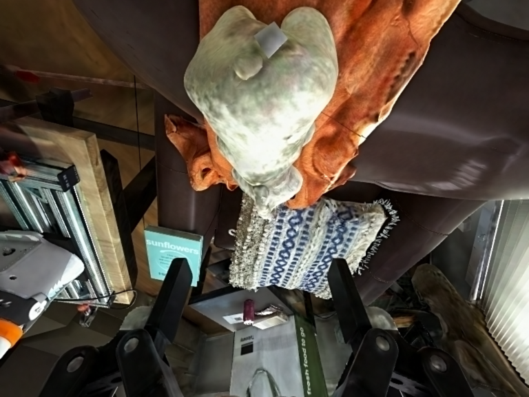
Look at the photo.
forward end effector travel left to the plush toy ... 44 millimeters
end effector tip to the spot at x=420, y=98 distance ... 240 millimeters
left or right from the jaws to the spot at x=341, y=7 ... right
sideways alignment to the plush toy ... 2 millimeters left
